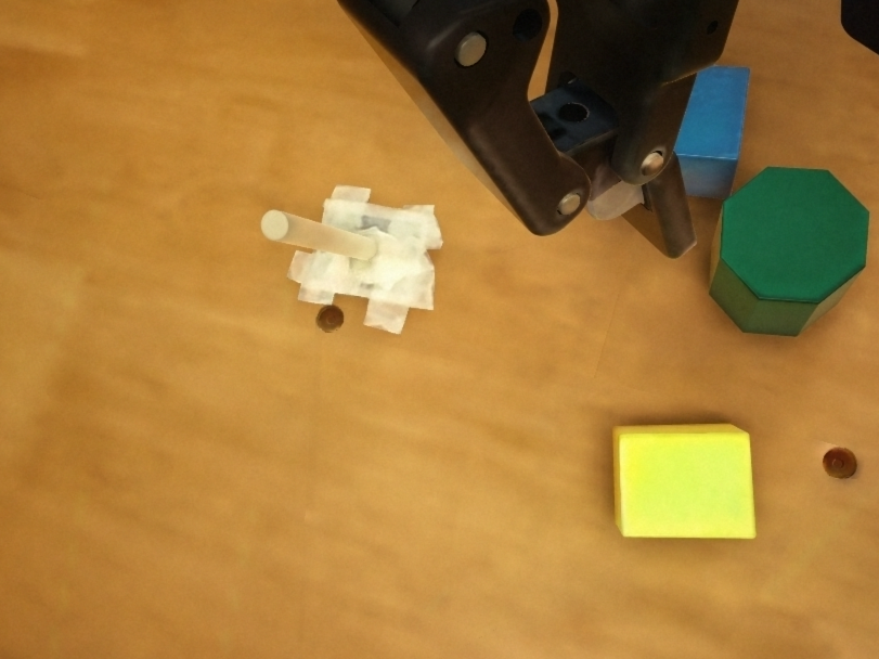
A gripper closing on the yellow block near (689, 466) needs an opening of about 0.036 m.
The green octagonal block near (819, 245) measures 0.041 m across.
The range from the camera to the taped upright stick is 0.343 m.
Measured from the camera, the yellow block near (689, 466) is 0.285 m away.
